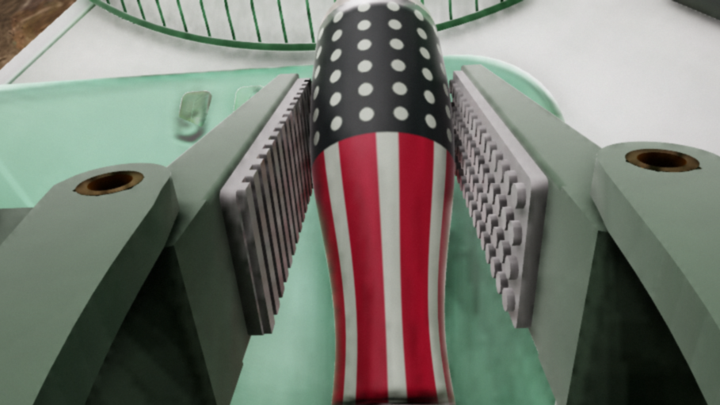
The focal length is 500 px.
> In this picture, how far from the camera is the green wire fan guard at (150, 25)? (Unit: millimeters)
220 mm
> Side offset from my fingertips to the green wire fan guard at (150, 25)? (Unit: millimeters)
Left: 101 mm
> How far is the green wire fan guard at (150, 25) displaced vertically from the end effector's aim, in the end effector frame? (Unit: millimeters)
Up: 9 mm
